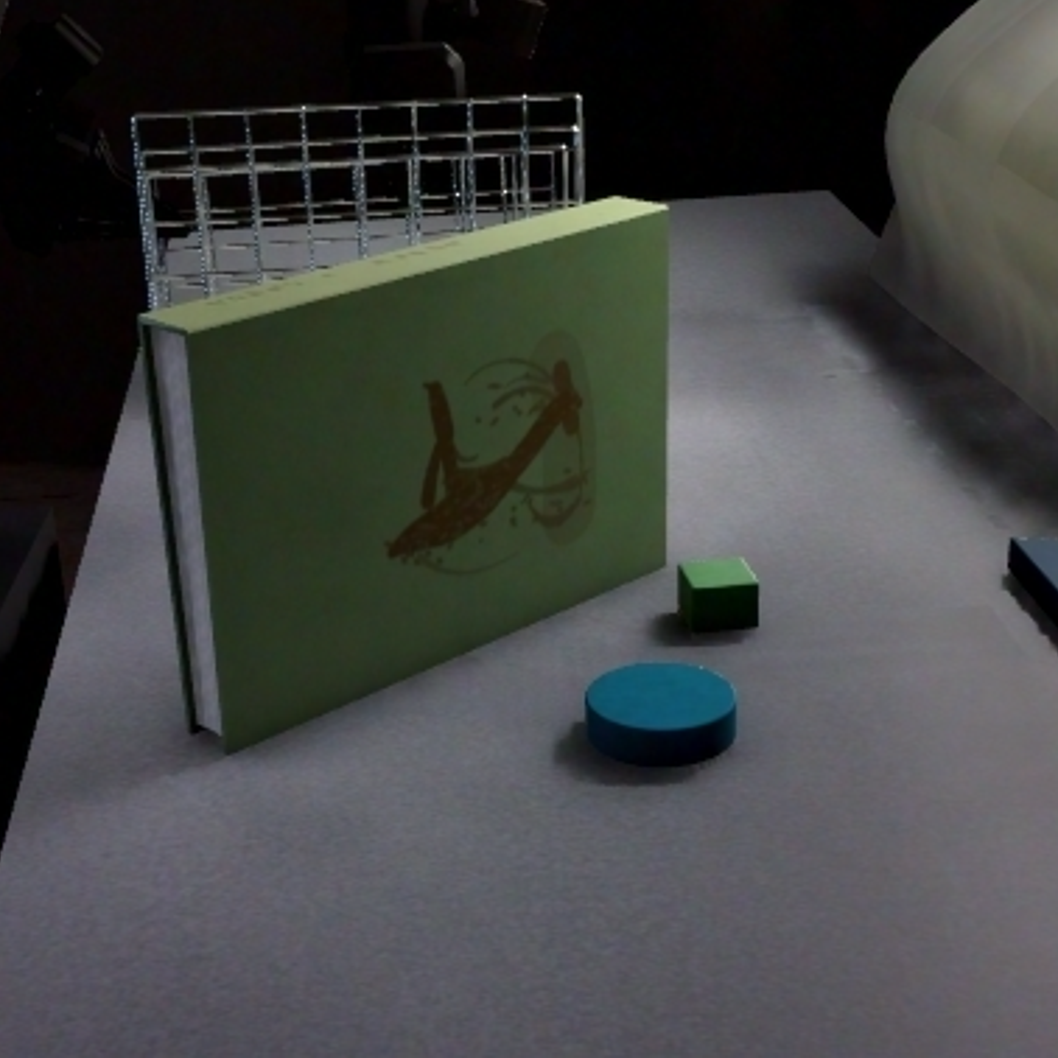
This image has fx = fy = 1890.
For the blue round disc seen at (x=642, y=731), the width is 2 in.
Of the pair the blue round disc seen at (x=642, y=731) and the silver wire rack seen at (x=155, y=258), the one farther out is the silver wire rack.
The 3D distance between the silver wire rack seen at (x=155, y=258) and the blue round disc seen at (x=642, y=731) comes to 21 in.
